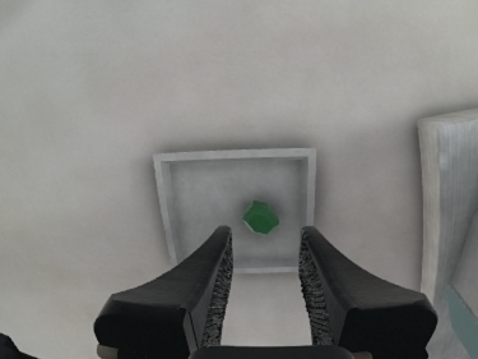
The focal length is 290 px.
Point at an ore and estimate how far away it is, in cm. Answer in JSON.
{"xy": [256, 213], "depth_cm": 14.7}
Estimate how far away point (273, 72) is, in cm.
13.7
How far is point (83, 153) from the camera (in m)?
0.15
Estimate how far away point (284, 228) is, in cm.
16.4
